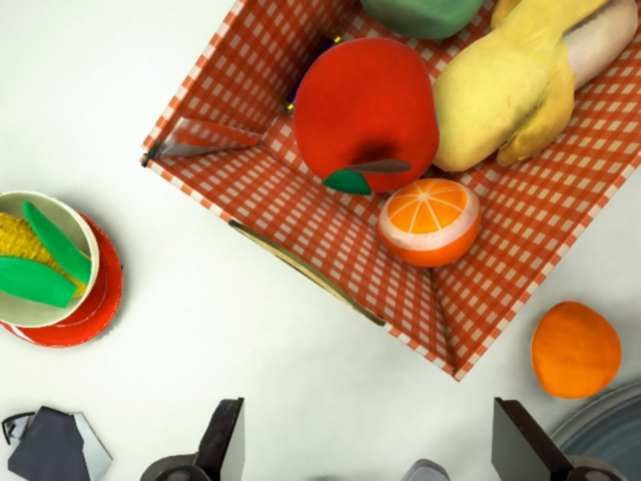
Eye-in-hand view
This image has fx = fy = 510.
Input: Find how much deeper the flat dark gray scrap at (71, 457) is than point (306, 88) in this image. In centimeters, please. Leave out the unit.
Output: 10.7
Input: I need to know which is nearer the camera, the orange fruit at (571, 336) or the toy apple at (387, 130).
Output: toy apple
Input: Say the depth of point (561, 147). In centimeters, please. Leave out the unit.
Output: 26.5
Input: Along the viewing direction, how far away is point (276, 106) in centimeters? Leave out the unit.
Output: 30.0
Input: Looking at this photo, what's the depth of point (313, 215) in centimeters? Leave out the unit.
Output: 27.7
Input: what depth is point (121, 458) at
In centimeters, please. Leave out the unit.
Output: 36.1
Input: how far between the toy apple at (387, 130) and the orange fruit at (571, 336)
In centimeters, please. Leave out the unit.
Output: 16.7
